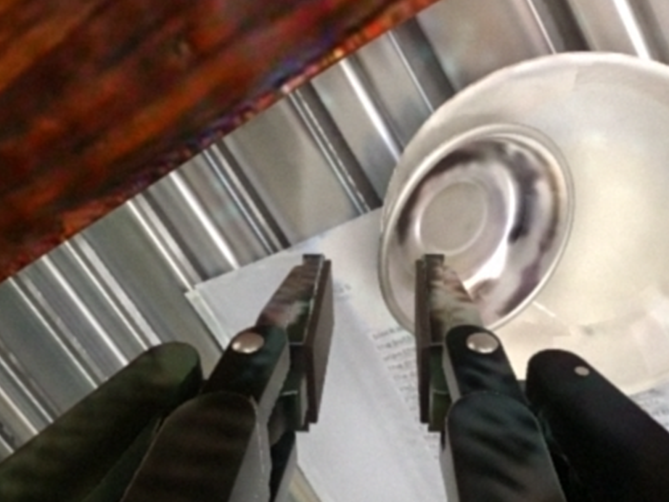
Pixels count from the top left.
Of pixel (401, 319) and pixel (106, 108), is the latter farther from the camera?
Yes
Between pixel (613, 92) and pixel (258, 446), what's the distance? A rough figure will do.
I get 12 centimetres.
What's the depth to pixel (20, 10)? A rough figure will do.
Approximately 21 centimetres.
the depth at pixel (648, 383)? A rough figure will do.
Depth: 16 centimetres.
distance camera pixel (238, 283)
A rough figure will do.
Approximately 23 centimetres.
